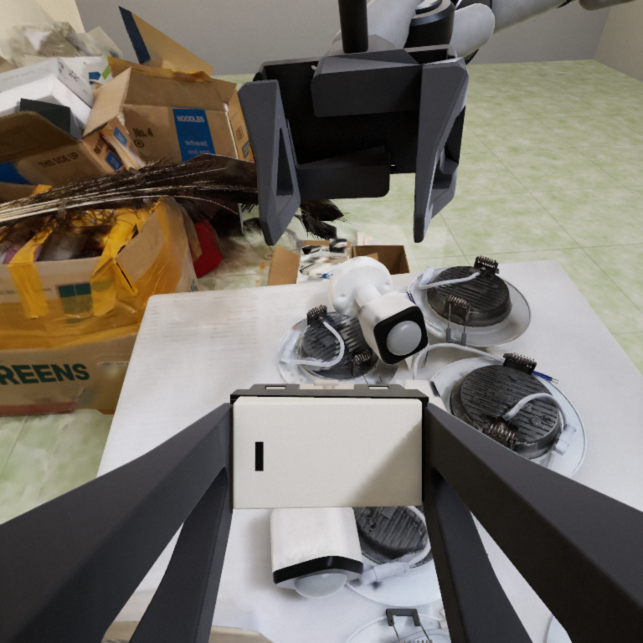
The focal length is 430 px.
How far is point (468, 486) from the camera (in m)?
0.07
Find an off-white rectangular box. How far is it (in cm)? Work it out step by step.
Position in the image: (335, 443)
Endpoints: (232, 445), (424, 442)
Apparent span = √((424 - 232)² + (445 - 442)²) = 192 px
Actual span ≈ 4.0 cm
Depth = focal length × actual span / apparent span = 430 × 4.0 / 192 = 9.0 cm
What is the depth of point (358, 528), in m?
0.28
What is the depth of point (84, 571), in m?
0.04
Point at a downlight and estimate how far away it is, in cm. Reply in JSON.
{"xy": [472, 310], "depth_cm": 39.1}
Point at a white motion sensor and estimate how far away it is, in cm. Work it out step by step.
Position in the image: (322, 544)
Endpoints: (271, 553), (361, 551)
Apparent span = √((361 - 271)² + (553 - 551)²) = 90 px
Actual span ≈ 5.5 cm
Depth = focal length × actual span / apparent span = 430 × 5.5 / 90 = 26.3 cm
